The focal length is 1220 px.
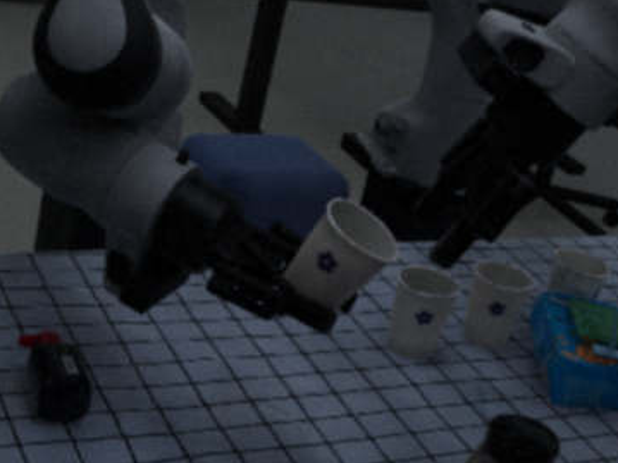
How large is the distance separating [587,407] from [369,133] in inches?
28.63

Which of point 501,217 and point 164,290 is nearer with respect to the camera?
point 501,217

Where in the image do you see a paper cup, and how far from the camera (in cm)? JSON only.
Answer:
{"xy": [575, 276], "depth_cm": 144.8}

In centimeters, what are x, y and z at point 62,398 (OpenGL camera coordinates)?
(-21.4, -14.5, -107.3)

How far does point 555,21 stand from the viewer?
98.1 cm

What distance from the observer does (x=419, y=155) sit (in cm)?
176.6

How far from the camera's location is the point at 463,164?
1065 mm

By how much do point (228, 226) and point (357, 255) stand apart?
127mm

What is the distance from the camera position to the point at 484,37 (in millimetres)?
970

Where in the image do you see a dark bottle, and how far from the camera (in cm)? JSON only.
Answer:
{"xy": [55, 365], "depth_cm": 108.3}

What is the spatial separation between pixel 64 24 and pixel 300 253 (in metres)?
0.26

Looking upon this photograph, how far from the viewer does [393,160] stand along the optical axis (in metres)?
1.81

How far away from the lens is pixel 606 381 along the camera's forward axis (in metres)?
1.31

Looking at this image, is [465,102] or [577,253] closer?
[577,253]

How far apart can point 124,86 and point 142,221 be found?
4.80 inches

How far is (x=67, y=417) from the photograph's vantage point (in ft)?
3.56

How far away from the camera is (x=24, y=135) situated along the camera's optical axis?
1037mm

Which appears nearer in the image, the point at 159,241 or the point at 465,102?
the point at 159,241

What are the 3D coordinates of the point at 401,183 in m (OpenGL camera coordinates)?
(0.134, 0.070, -1.759)
